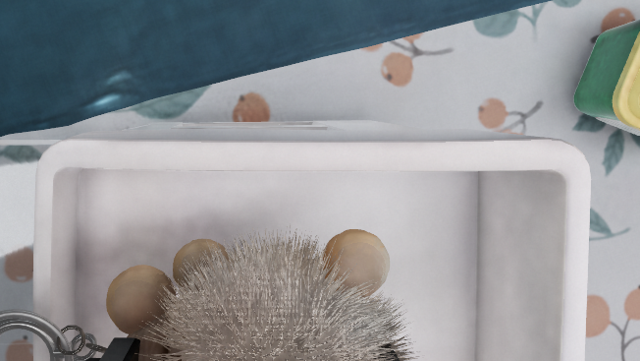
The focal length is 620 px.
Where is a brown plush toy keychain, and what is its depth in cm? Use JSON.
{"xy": [293, 304], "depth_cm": 13.2}
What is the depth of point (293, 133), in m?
0.202
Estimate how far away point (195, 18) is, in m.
0.396
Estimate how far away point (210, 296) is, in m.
0.132
